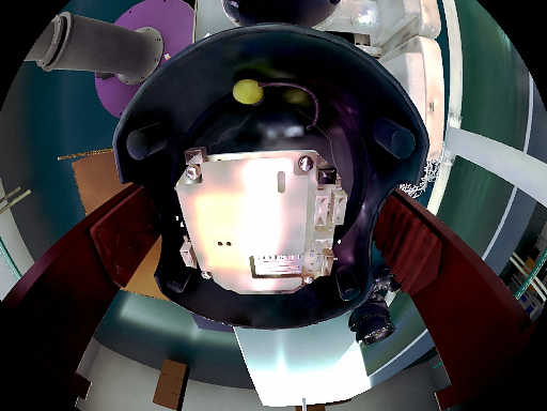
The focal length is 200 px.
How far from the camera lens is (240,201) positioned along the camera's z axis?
0.056 meters

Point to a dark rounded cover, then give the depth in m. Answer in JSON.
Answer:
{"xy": [288, 102], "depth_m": 0.069}

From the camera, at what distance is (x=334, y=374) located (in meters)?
0.861

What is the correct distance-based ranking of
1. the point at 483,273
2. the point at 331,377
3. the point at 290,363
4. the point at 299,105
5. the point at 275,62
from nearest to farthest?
the point at 483,273 < the point at 275,62 < the point at 299,105 < the point at 290,363 < the point at 331,377

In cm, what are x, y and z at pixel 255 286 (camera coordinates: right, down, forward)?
(-0.7, 3.2, 7.3)

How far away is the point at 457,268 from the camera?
3.0 cm

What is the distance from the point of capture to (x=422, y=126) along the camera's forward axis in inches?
1.45

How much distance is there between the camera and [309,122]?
75mm

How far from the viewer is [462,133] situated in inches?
8.47

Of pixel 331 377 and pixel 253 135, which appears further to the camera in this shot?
pixel 331 377

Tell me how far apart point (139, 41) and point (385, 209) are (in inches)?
31.82

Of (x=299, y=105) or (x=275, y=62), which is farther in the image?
(x=299, y=105)

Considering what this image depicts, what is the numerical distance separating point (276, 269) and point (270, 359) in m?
0.850

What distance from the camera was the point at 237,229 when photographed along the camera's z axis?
0.060 metres

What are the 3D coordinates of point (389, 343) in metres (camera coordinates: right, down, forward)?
(0.543, 0.643, 0.664)

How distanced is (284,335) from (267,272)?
0.610 meters

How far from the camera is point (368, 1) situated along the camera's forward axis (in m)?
0.124
